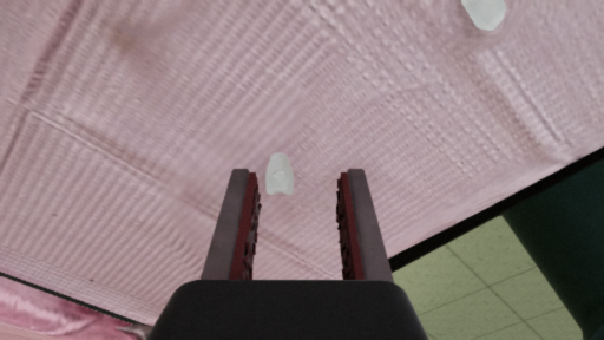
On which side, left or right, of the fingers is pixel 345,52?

Right

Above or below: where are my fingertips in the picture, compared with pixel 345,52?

Below

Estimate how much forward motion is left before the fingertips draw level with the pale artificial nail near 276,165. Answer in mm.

18 mm

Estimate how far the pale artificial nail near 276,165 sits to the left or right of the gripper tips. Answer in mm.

8 mm to the left

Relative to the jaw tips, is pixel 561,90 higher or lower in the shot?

Higher

